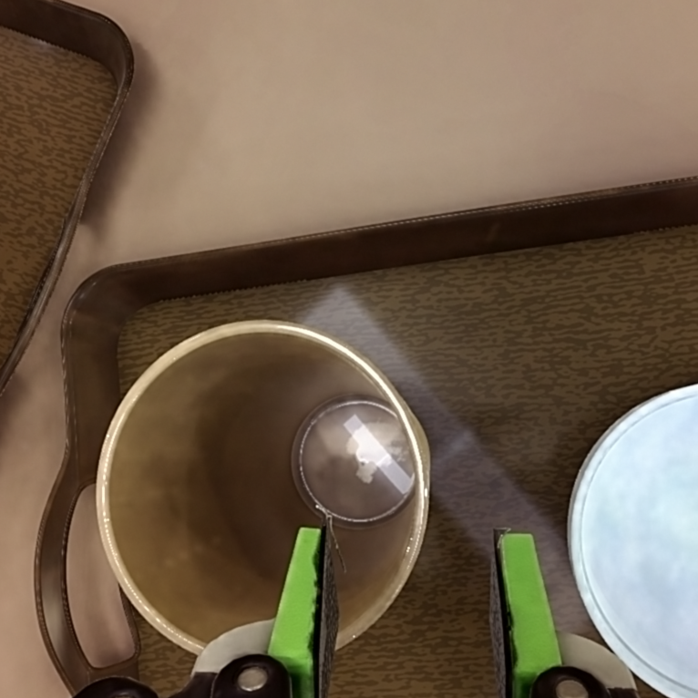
### Which is farther away in this picture, the spot at <670, 11> or the spot at <159, 536>?
the spot at <670, 11>

### Measure the straight-line distance from the spot at <535, 651> to the spot at <670, 11>. Report lengths in centimetres.
33.5 cm

### I need to know if the spot at <471, 579> is closer than 19 cm to the camera. Yes or no?
no

### Estimate the camera's range to the spot at <521, 600>. Report lengths in centimetres.
12.9 cm

### Which one is less deep in the scene, the spot at <76, 417> or the spot at <535, 651>?
the spot at <535, 651>

### Estimate the real-world distance between the spot at <364, 302> and the spot at <471, 579>. Report lengths in centimetres.
13.8 cm

